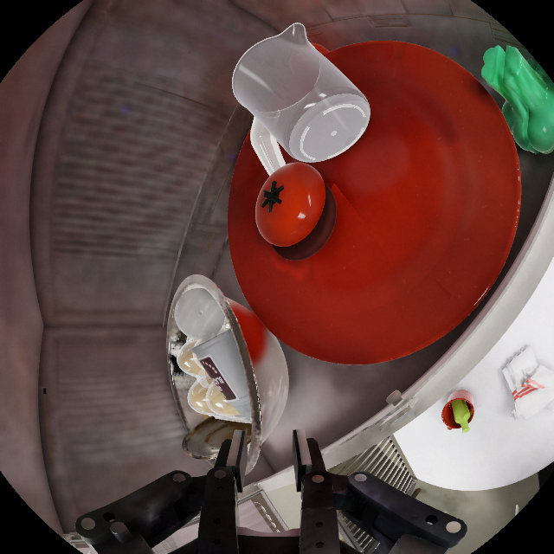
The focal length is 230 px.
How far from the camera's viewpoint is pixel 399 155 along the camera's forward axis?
0.12m

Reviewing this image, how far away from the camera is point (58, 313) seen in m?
0.22

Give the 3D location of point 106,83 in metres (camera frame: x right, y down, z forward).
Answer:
(-0.160, -0.181, 0.120)

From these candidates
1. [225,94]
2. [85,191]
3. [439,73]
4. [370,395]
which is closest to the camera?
[439,73]

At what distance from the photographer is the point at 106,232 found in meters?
0.22

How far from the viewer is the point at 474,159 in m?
0.08

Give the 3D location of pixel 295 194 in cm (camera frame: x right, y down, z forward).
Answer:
(1.2, -5.5, 14.9)

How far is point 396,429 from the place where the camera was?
96mm

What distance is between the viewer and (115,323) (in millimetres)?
289

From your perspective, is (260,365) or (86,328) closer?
(260,365)

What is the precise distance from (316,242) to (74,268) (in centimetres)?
28.6

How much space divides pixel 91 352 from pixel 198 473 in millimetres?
212

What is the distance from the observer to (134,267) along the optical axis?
0.876ft

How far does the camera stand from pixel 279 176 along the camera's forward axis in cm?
16.3

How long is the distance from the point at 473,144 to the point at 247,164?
8.49 inches

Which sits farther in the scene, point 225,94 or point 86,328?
point 86,328

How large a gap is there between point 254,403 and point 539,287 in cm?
69.9
